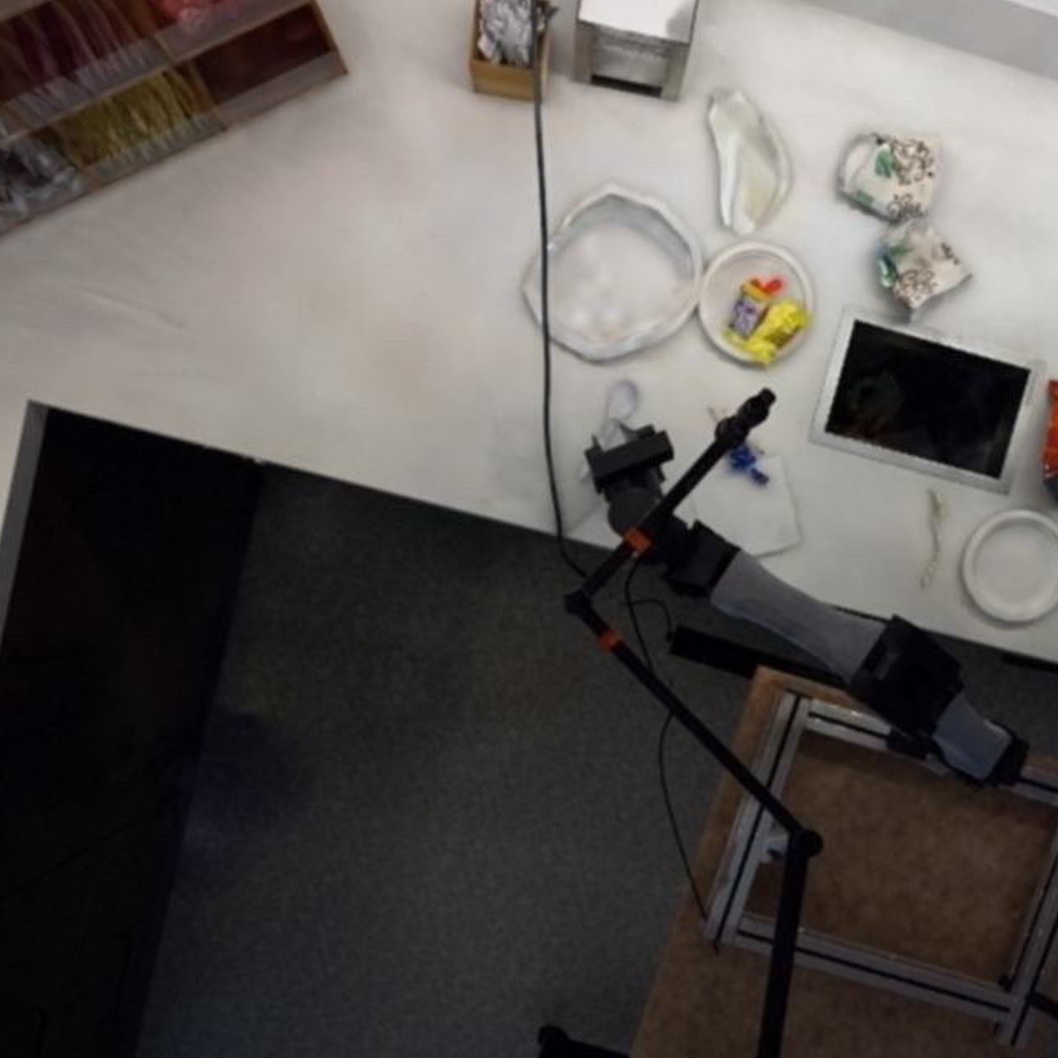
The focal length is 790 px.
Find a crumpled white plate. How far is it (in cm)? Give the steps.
Position in the image: (765, 189)
Edge pixels: (719, 163), (785, 154)
Apparent span = sqrt((785 - 719)**2 + (163 - 154)**2) = 67 px
True span ~ 8.8 cm
Depth = focal length * true span / apparent span = 790 * 8.8 / 67 = 103.8 cm
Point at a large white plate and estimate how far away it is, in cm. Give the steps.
Position in the image: (671, 271)
Edge pixels: (625, 188), (625, 351)
Apparent span = 351 - 188 = 163 px
True span ~ 19.6 cm
Depth = focal length * true span / apparent span = 790 * 19.6 / 163 = 95.0 cm
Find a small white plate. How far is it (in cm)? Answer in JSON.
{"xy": [755, 264], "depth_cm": 103.8}
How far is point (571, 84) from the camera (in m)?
1.013
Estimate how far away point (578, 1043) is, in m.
1.920
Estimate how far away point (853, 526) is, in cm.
107.6
